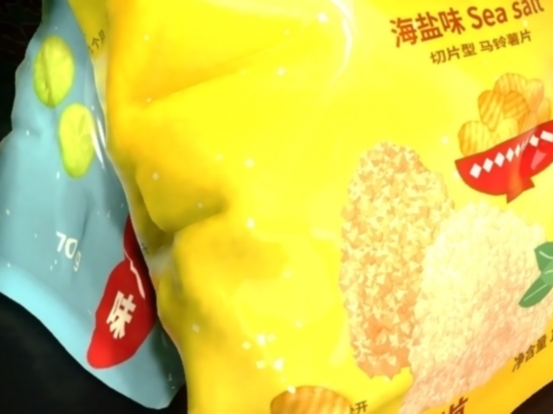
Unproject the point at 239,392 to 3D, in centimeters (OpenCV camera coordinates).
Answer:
(-0.9, 4.4, 18.9)

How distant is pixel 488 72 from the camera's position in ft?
0.69

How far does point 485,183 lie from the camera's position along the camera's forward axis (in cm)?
20.9

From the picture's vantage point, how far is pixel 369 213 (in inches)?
7.50

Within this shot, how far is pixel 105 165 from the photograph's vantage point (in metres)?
0.24

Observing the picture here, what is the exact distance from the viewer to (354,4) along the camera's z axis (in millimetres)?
188

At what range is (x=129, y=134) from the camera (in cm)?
19.5

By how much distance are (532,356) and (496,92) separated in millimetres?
88

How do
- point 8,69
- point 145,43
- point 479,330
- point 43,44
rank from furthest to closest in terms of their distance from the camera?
point 8,69, point 43,44, point 479,330, point 145,43

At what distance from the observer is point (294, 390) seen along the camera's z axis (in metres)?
0.19

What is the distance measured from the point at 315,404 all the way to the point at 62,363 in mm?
94

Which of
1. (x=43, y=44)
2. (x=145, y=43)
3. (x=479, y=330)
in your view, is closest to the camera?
(x=145, y=43)

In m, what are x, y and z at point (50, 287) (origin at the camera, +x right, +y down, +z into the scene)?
(-0.070, 0.025, 0.253)

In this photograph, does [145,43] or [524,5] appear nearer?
[145,43]

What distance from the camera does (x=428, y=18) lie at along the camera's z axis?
200mm

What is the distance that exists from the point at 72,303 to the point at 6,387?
30mm

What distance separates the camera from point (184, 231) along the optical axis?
0.19 metres

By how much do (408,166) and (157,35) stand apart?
0.07 metres

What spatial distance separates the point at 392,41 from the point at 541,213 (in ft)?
0.24

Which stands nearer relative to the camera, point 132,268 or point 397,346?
point 397,346

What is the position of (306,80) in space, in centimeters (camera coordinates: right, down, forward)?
(0.7, -2.9, 18.6)

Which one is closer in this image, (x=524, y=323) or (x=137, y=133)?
(x=137, y=133)

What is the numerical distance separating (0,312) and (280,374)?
0.12 m
